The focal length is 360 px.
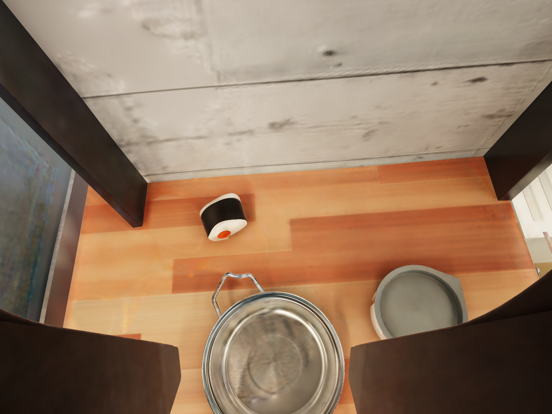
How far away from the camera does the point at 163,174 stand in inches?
13.13

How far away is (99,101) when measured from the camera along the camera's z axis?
0.786 ft

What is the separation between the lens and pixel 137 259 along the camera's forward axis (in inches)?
12.40

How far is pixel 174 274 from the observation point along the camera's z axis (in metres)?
0.31

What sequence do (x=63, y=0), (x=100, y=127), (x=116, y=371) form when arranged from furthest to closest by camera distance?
1. (x=100, y=127)
2. (x=63, y=0)
3. (x=116, y=371)

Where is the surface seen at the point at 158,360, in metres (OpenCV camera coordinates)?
(-0.028, 0.037, 0.087)

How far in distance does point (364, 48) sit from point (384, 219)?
6.15 inches

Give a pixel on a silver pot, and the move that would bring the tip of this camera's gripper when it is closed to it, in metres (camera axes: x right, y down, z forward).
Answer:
[283, 333], offset (0.009, 0.054, 0.179)

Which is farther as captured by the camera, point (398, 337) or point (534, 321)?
point (398, 337)

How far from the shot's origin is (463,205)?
0.32 meters

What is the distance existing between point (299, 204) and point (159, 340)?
16.3 centimetres

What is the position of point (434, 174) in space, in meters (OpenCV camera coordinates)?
(0.147, -0.030, 0.335)

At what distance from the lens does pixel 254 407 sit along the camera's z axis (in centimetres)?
26.5

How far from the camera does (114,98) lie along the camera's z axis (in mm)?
238

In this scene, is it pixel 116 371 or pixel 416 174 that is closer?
pixel 116 371

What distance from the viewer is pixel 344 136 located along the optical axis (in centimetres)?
29.4

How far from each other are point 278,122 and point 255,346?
0.17m

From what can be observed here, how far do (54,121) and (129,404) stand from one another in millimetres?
196
